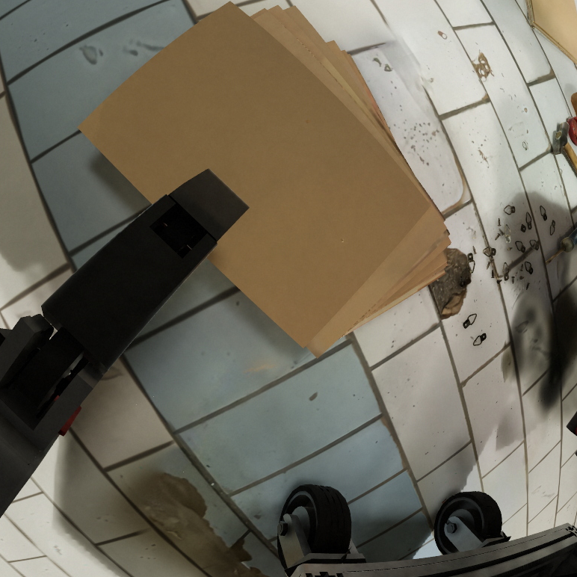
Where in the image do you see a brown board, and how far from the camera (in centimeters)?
(313, 49), 32.6 centimeters

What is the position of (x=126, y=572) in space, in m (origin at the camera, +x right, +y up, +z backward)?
(-0.282, -0.517, -0.439)

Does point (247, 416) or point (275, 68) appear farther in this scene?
point (247, 416)

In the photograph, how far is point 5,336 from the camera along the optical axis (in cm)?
15.4

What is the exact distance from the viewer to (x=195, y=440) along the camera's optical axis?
0.43m

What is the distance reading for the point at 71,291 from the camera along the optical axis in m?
0.13

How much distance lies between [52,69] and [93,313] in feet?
1.34

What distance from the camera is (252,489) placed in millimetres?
458

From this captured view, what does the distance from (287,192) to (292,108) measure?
0.09 metres

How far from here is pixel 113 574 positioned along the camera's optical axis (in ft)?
1.42

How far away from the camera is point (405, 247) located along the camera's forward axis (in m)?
0.37

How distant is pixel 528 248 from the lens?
512mm

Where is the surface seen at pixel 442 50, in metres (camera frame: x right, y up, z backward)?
(0.247, 0.371, -0.428)

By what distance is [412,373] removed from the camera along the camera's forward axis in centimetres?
48.6

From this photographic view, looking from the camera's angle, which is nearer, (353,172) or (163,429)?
(353,172)

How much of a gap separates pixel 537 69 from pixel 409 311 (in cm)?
56.5

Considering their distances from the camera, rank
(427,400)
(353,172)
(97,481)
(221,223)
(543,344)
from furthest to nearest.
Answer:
(543,344) > (427,400) > (97,481) > (353,172) > (221,223)

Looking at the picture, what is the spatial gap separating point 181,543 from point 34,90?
70.2 cm
